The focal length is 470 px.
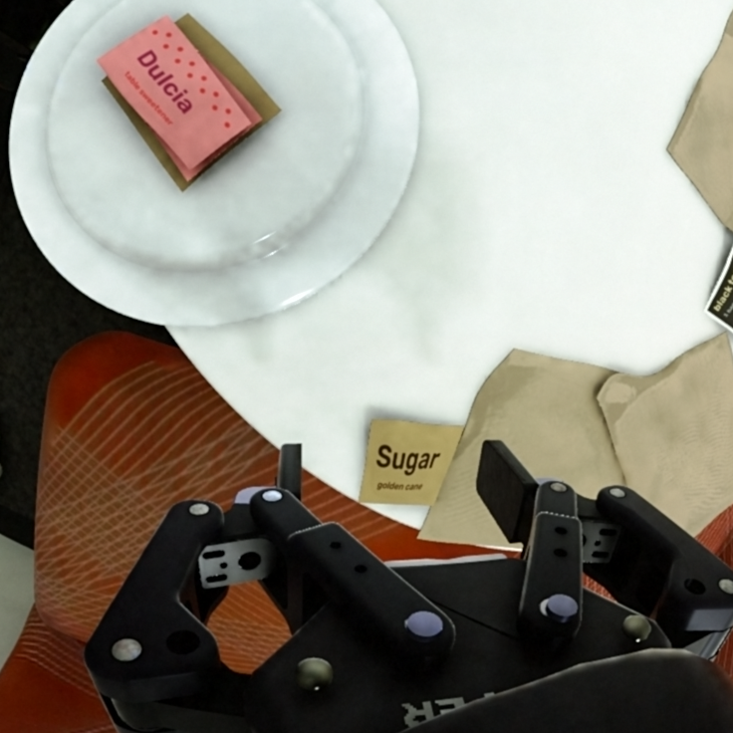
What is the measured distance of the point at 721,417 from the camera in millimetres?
247

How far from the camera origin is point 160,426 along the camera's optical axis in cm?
46.3

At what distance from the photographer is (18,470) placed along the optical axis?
901 mm

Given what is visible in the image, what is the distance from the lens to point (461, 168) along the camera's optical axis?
0.19 m

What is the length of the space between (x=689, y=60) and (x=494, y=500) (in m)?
0.27

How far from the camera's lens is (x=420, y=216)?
0.637ft

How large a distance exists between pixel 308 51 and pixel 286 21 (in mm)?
17

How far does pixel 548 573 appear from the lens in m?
0.08

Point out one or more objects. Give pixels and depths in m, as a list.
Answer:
- white plate [63,168]: 0.152 m
- pink packet [194,102]: 0.141 m
- brown napkin [695,403]: 0.240 m

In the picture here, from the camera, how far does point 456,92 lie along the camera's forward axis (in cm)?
18.1

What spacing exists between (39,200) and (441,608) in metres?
0.21

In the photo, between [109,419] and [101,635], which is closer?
[101,635]

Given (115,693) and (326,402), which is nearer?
(115,693)

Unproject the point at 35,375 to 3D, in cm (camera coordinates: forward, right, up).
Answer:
(85.1, -73.1, -1.8)

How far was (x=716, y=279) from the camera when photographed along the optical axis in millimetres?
226

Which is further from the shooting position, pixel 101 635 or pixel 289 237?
pixel 289 237

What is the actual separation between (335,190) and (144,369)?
1.229ft

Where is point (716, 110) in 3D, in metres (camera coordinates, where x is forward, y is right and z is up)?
(0.193, 0.212, 0.149)
